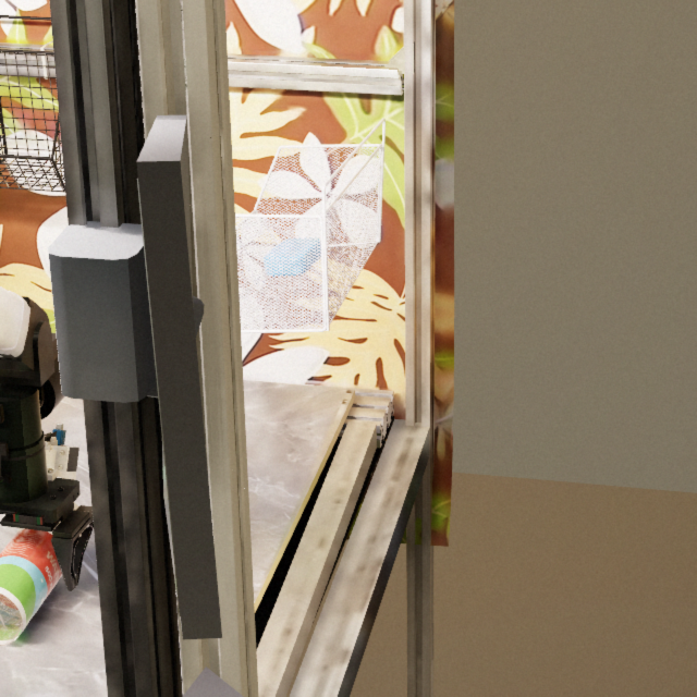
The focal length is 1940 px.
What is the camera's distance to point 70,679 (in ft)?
5.784

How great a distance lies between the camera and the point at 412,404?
227.9cm

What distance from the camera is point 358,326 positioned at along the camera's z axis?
7.490ft

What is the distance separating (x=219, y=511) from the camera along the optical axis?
46.08 inches

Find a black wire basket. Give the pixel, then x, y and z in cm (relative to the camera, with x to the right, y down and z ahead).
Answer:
(8,156), at (-36.4, -20.6, 207.7)

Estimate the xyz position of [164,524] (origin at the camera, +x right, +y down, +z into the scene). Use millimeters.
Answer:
(-114, 109, 1202)

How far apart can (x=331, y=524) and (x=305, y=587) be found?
121 millimetres

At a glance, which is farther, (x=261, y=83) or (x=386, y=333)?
(x=386, y=333)

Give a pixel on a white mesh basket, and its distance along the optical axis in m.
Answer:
[326, 258], 1.730 m

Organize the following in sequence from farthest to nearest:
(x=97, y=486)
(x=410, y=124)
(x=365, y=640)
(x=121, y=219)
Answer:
(x=410, y=124) > (x=365, y=640) > (x=97, y=486) > (x=121, y=219)

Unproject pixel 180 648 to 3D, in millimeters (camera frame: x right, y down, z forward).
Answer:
(-106, 189, 1222)

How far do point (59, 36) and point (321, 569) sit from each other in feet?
3.323

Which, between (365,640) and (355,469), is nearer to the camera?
(365,640)

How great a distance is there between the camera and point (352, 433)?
2202 mm

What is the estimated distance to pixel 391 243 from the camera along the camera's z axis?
2.228 metres

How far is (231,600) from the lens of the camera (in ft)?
3.928

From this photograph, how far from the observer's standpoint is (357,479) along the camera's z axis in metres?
2.122

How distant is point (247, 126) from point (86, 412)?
3.667 feet

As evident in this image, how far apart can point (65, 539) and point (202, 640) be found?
597 mm
